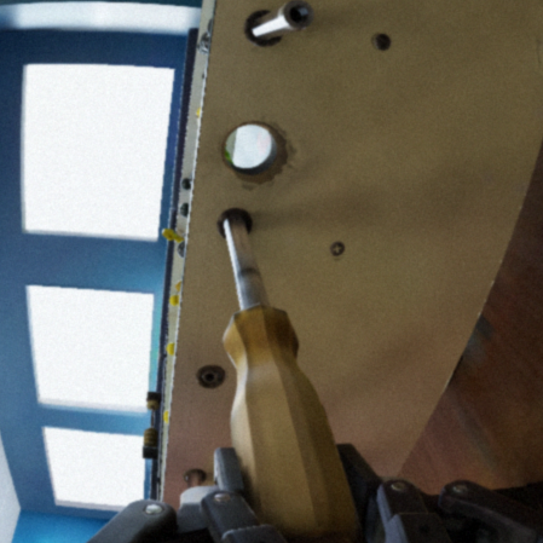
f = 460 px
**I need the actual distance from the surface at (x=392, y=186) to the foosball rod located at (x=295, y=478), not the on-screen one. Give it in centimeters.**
28.3

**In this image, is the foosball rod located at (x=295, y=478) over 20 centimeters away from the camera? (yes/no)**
No

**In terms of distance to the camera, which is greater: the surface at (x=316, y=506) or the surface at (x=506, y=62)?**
surface at (x=506, y=62)

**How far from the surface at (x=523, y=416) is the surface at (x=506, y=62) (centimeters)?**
94.8

